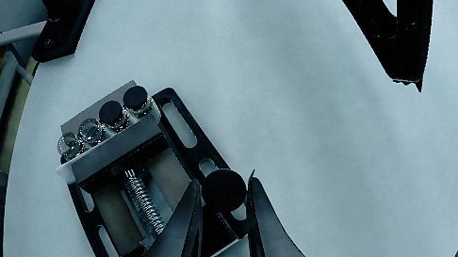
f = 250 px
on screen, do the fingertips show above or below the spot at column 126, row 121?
below

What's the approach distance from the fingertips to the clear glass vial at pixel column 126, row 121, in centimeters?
7.4

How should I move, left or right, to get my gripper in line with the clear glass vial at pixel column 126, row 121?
left

